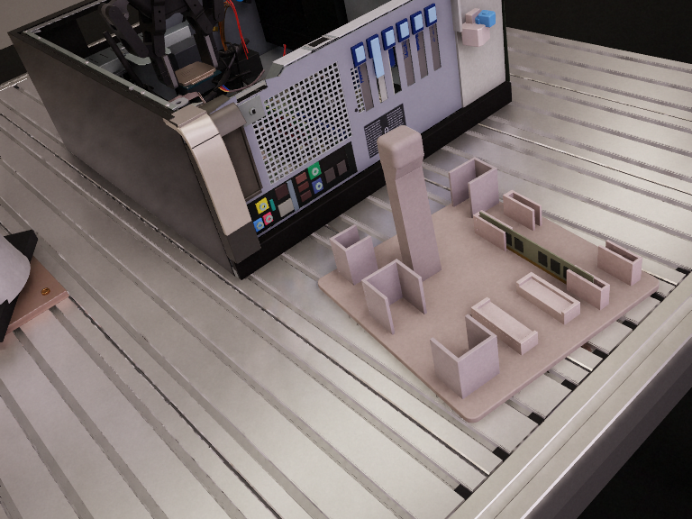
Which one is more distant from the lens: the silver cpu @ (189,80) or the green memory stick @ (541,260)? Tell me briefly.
The silver cpu, it's more distant.

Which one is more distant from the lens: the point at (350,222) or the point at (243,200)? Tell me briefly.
The point at (350,222), it's more distant.

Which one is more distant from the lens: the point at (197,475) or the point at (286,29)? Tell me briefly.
The point at (286,29), it's more distant.

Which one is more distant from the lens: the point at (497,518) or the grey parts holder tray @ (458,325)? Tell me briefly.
The grey parts holder tray @ (458,325), it's more distant.

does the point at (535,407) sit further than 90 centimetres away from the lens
no

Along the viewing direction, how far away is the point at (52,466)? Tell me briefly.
Depth: 57.0 centimetres.

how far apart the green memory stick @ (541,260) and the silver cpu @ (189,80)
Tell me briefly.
My estimate is 41.2 centimetres.

